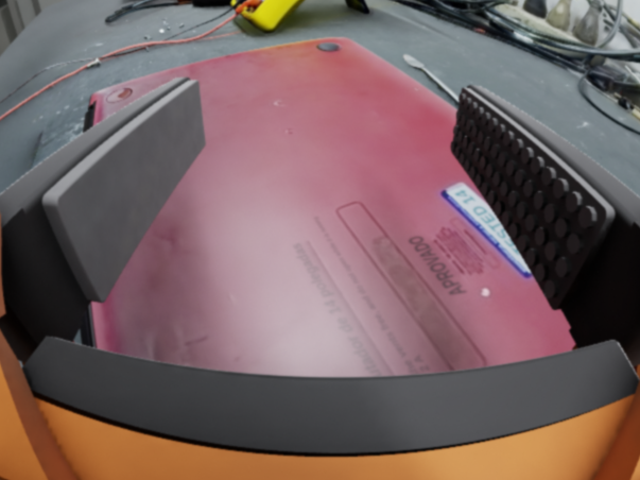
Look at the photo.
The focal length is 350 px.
Straight-line range from the fingertips to the cable at (594, 51): 0.365 metres.
From the hand camera's perspective, pixel (431, 219) is offset from the gripper centerline by 0.048 metres down.
The approach depth from the fingertips to pixel (312, 200) is about 0.014 metres.
The forward distance from the fingertips along the approach axis to pixel (431, 219) is 0.005 metres.
The TCP, moving up or down in the tool frame to center on pixel (312, 200), needs to go 0.045 metres down.
Pixel (431, 219) lies to the gripper's right.
